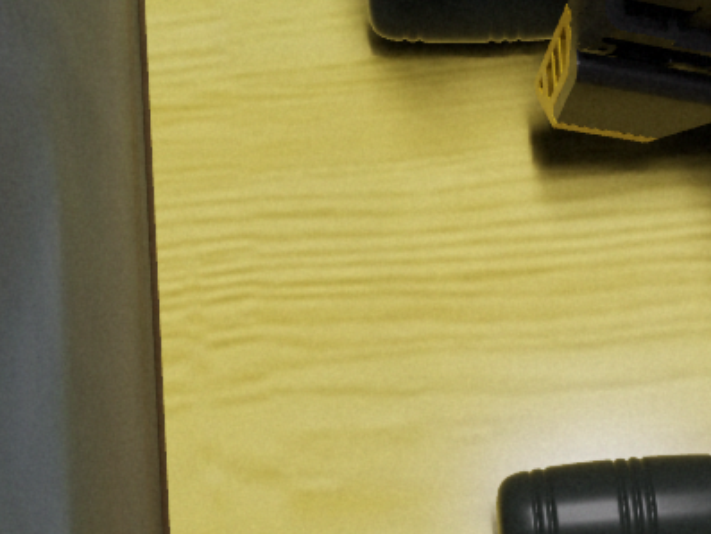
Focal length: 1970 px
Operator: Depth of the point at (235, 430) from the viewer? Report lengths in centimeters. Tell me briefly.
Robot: That's 61.7 cm.
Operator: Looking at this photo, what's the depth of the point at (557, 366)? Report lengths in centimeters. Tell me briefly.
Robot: It's about 61.4 cm away.
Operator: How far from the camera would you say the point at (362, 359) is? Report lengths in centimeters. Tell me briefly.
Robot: 62.1 cm.
